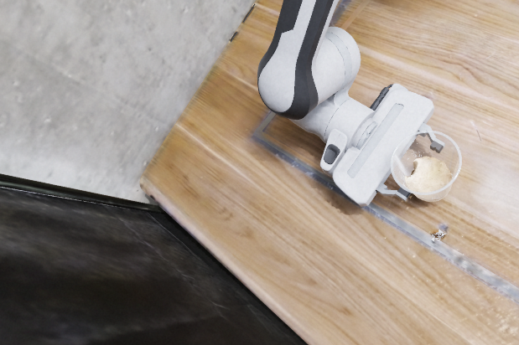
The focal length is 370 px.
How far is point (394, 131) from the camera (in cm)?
59.1
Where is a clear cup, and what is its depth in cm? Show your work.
Position in the image: (401, 156)
Opposite edges: (396, 145), (455, 179)
Span in the image = sqrt((455 - 396)^2 + (179 - 145)^2) = 68 px
Actual span: about 9.4 cm
Depth = focal length * actual span / span in the image = 370 * 9.4 / 68 = 51.1 cm
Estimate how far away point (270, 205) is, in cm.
74.2
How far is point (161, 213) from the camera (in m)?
0.94
